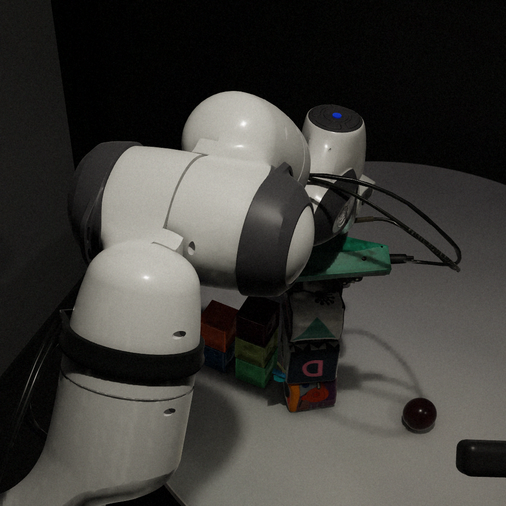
Question: Please report the distance between the lens and the green cube at column 243, row 372. A rough figure will do.
Answer: 1.7 metres.

Question: Please report the distance between the lens and the yellow green cube at column 252, row 353. A rough figure will do.
Answer: 1.6 metres.

Question: Please report the distance between the lens and the red cube at column 256, row 328. A rough figure will do.
Answer: 1.6 metres.

Question: Please report the distance between the lens and the dark red toy plum. A rough figure will do.
Answer: 1.6 metres.

